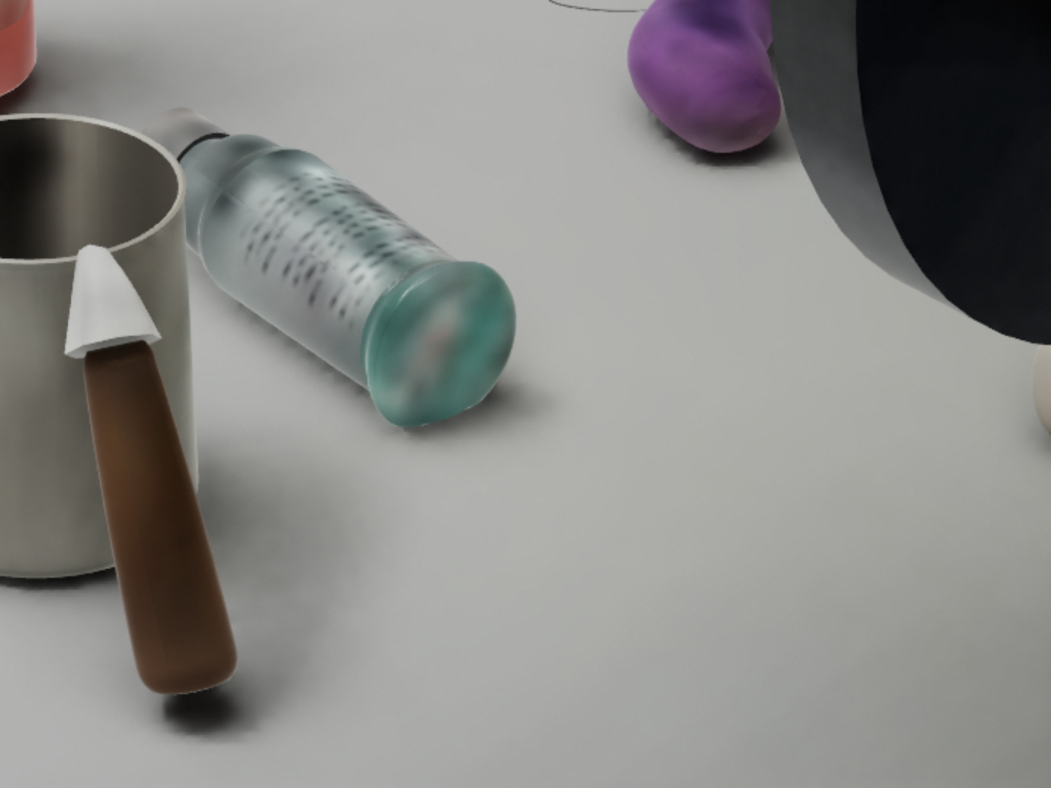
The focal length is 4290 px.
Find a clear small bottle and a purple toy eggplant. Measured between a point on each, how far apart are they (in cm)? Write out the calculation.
Clear small bottle: at (239, 209), depth ≈ 113.1 cm
Purple toy eggplant: at (709, 37), depth ≈ 123.0 cm
Offset in the image plane ≈ 14.3 cm
Depth offset = 123.0 − 113.1 = 9.9 cm
Distance = √(offset in the image plane² + depth offset²) = √(14.3² + 9.9²) = 17.4 cm
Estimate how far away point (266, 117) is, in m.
1.246
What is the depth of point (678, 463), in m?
1.089
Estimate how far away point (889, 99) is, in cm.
55.1
